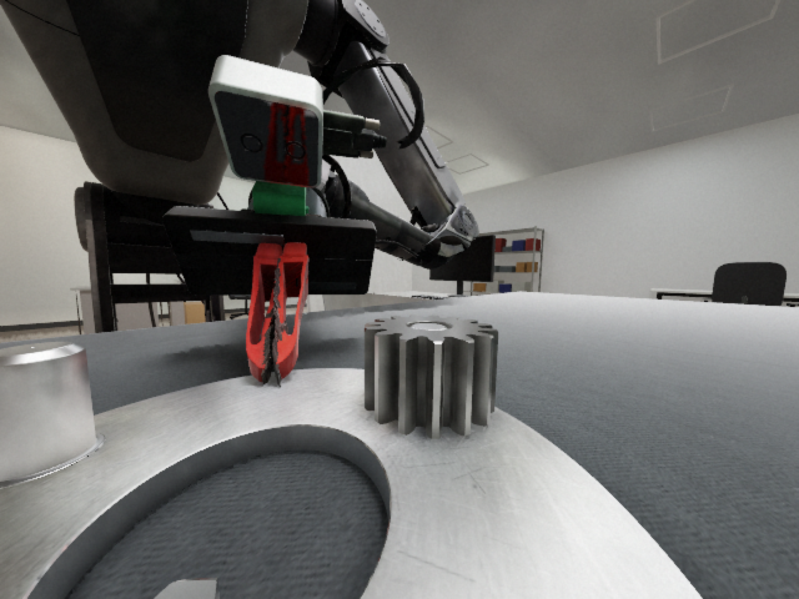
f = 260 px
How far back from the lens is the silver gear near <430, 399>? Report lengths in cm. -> 7 centimetres
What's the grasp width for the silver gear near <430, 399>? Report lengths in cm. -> 4 centimetres
